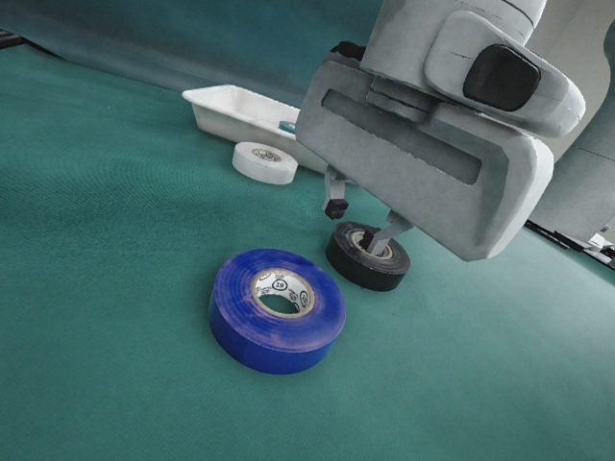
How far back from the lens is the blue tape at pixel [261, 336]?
127 mm

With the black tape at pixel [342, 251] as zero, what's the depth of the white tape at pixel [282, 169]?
99 mm

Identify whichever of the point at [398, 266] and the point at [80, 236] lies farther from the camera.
The point at [398, 266]

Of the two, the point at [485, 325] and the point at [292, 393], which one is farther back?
The point at [485, 325]

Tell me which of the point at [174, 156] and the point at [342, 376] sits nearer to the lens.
The point at [342, 376]

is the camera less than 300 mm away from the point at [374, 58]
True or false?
True

